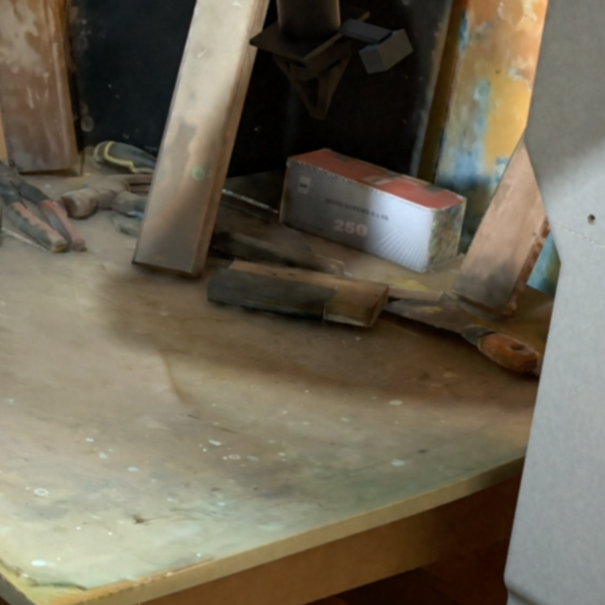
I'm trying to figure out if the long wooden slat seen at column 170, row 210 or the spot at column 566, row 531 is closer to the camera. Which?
the spot at column 566, row 531
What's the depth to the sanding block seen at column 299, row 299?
1.97 m
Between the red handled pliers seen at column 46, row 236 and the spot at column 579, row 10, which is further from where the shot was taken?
the red handled pliers seen at column 46, row 236
